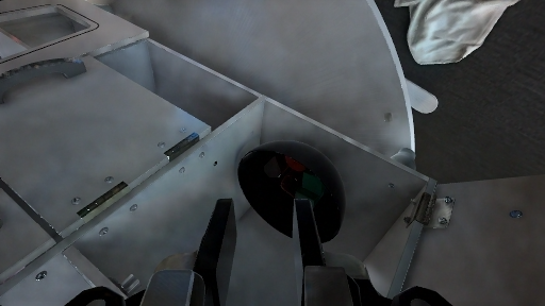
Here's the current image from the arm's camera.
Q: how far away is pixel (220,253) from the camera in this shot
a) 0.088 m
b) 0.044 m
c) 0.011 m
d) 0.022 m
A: a) 0.088 m
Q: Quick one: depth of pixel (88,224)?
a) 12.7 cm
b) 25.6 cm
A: b) 25.6 cm
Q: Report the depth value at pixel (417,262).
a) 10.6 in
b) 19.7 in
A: a) 10.6 in
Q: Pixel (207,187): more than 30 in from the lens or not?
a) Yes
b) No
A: b) No
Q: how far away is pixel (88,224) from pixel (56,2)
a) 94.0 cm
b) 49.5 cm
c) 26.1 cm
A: b) 49.5 cm
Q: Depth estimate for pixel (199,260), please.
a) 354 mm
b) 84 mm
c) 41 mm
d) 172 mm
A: b) 84 mm
